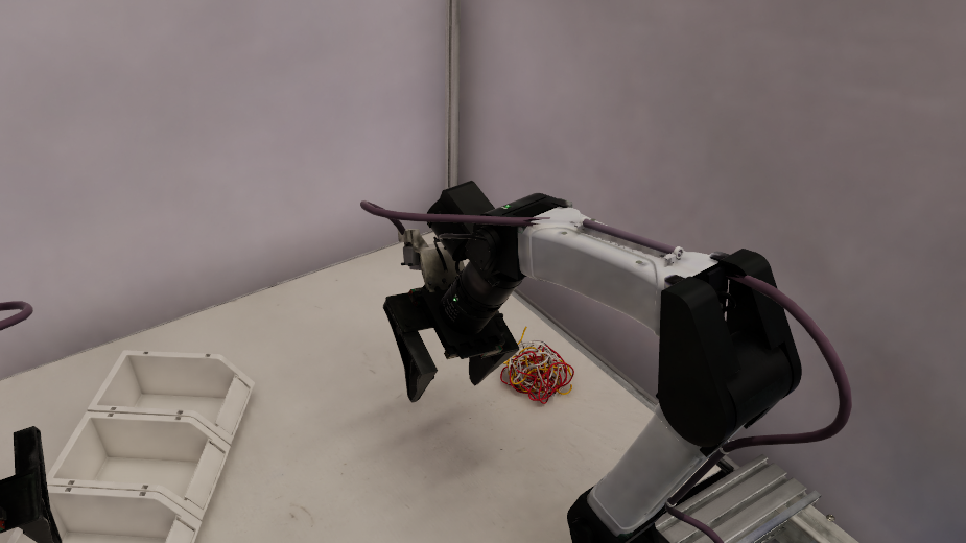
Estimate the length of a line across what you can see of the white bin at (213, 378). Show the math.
Physical size ≈ 18.8 cm
Opposite edges: (109, 372), (246, 404)
Size in pixels = sqrt((246 - 109)^2 + (404 - 372)^2) = 141 px
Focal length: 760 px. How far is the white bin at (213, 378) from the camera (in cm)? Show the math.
Depth = focal length * physical size / size in pixels = 760 * 18.8 / 141 = 101.3 cm
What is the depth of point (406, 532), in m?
0.918
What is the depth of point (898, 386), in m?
0.807
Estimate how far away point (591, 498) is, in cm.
75.3
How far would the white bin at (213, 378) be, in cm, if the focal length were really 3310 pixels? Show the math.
Depth = focal length * physical size / size in pixels = 3310 * 18.8 / 141 = 441.3 cm
